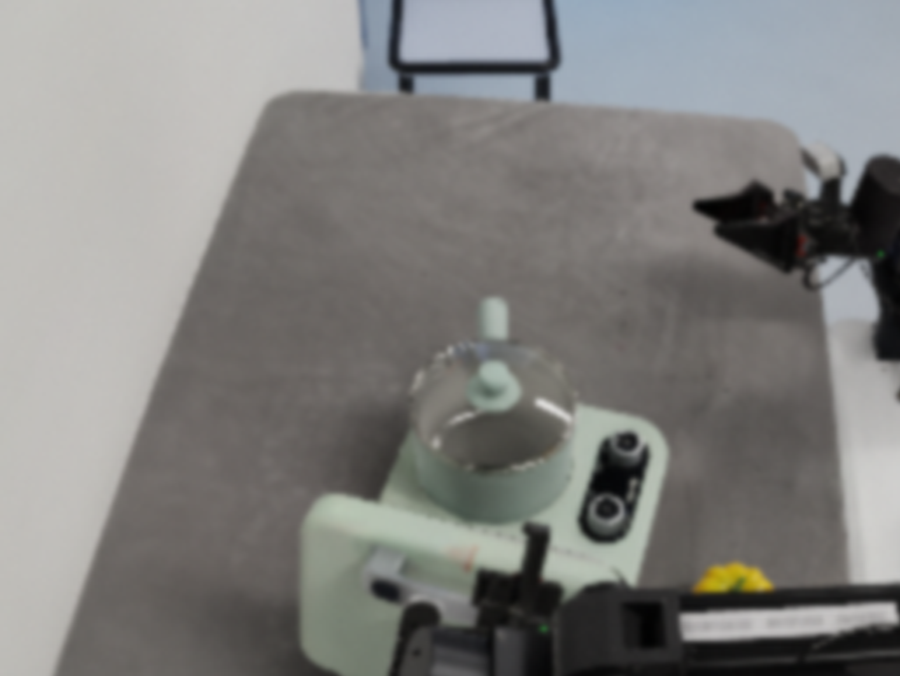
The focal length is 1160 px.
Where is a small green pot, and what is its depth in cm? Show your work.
Position in the image: (523, 485)
Endpoints: (421, 479), (570, 466)
Size in the image = √((570 - 421)² + (479 - 466)²) = 150 px
Real size ≈ 14.2 cm
Depth = focal length × real size / size in the image = 1160 × 14.2 / 150 = 109.8 cm
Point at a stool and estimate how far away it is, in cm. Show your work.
Position in the image: (492, 29)
Endpoints: (389, 42), (559, 42)
Size in the image = 559 - 389 = 170 px
Real size ≈ 34.2 cm
Depth = focal length × real size / size in the image = 1160 × 34.2 / 170 = 233.4 cm
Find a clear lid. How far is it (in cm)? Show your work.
Position in the image: (523, 415)
Endpoints: (410, 404), (577, 404)
Size in the image = 577 - 410 = 167 px
Real size ≈ 15.6 cm
Depth = focal length × real size / size in the image = 1160 × 15.6 / 167 = 108.4 cm
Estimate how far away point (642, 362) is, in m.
1.31
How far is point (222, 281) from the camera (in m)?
1.40
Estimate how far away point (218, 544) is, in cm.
115.3
